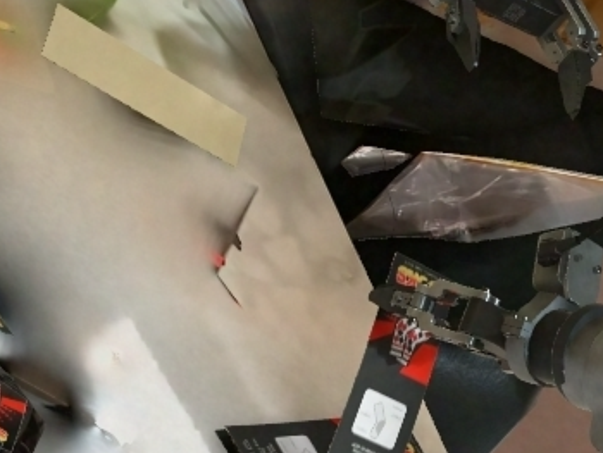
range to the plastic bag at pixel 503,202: 11.4 ft
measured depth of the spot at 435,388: 11.5 ft
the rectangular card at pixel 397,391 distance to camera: 10.2 ft
